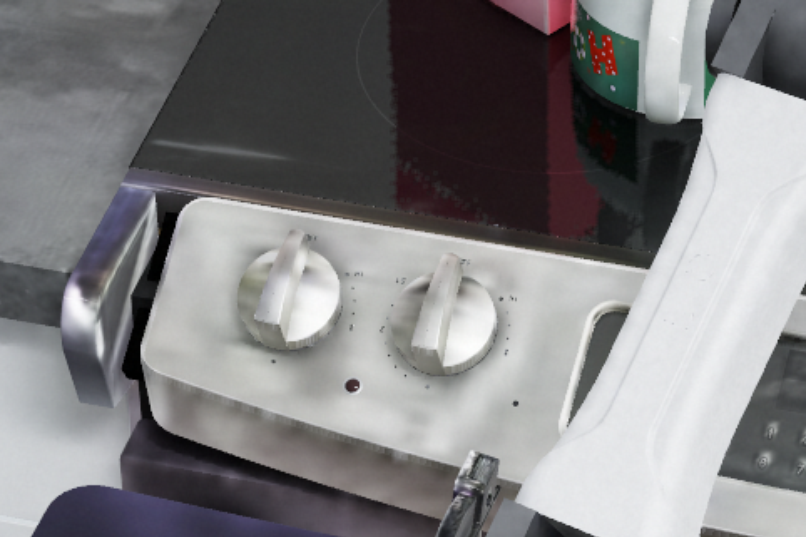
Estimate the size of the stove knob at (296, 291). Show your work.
Real size: about 5.2 cm
Edges: (249, 332), (330, 264)
Apparent size = sqrt((330 - 249)^2 + (332 - 264)^2) = 106 px
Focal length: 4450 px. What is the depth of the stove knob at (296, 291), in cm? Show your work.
Depth = focal length * real size / apparent size = 4450 * 5.2 / 106 = 218.3 cm
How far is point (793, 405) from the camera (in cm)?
212.5
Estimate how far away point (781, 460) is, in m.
2.115
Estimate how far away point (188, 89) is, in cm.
229.4
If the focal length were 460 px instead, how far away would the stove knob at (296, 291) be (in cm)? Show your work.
Depth = focal length * real size / apparent size = 460 * 5.2 / 106 = 22.6 cm
